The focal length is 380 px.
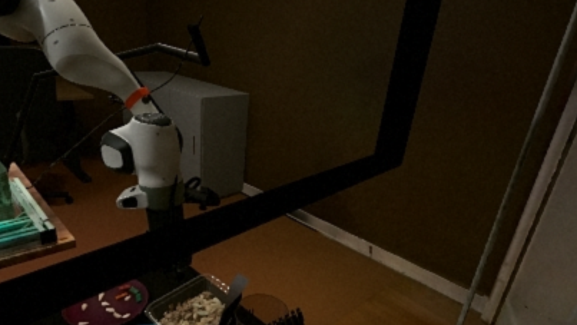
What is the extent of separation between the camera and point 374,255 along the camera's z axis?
2487 mm

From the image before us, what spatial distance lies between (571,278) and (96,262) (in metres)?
2.11

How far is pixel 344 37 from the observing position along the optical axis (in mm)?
2385

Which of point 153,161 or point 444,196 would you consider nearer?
point 153,161

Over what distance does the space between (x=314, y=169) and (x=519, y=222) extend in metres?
1.28

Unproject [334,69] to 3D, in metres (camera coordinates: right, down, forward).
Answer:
(0.280, -0.576, 2.468)

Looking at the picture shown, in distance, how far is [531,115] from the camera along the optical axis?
1.82 meters

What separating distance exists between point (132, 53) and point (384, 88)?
145.6cm

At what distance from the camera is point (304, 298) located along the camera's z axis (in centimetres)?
204.1

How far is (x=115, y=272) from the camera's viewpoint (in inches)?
7.78

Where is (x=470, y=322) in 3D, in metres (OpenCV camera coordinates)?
(0.964, 0.857, 2.014)

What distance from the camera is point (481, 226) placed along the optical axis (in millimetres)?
2032

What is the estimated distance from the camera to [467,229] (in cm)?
208.2

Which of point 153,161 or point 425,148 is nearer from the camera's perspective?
point 153,161

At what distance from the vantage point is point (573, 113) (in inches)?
64.92

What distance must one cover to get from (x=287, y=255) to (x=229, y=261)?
37.7 cm

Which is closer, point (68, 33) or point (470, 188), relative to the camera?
point (68, 33)
